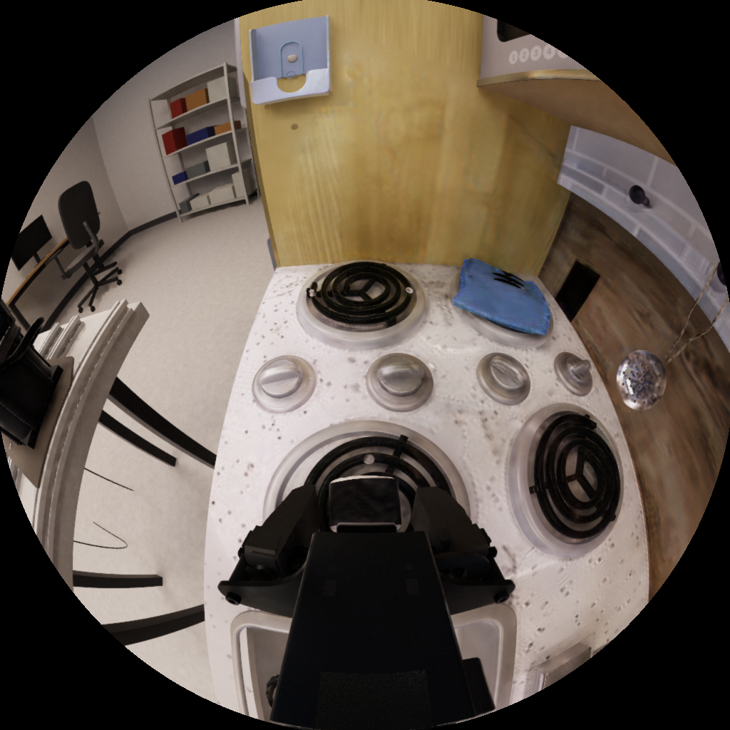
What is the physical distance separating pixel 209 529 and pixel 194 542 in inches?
29.84

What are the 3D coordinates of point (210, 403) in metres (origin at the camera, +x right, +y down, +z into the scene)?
(-0.597, 0.150, 0.855)

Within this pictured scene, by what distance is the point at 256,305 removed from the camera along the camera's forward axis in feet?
3.893

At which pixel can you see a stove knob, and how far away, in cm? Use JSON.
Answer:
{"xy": [289, 381], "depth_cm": 19.0}

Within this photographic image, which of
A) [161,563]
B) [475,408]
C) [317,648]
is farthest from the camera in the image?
[161,563]

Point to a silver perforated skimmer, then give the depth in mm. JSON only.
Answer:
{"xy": [651, 402], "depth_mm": 110}

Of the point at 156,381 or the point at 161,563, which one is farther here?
the point at 156,381

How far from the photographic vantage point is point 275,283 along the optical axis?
0.286 m

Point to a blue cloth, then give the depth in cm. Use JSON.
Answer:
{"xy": [501, 304], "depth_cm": 23.2}

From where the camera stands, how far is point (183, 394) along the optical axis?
34.45 inches

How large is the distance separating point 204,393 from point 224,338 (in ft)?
0.963

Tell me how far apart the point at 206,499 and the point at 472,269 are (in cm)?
92.7

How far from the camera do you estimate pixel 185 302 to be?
124.4cm

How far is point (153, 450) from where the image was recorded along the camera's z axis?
1.961ft

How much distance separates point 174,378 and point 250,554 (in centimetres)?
118.1

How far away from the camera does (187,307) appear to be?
1.213m

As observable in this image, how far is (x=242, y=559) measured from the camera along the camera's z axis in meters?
0.067

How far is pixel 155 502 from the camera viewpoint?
0.602 meters

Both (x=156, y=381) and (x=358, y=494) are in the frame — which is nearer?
(x=358, y=494)

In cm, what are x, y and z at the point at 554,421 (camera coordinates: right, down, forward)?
(14.8, 4.4, 15.7)
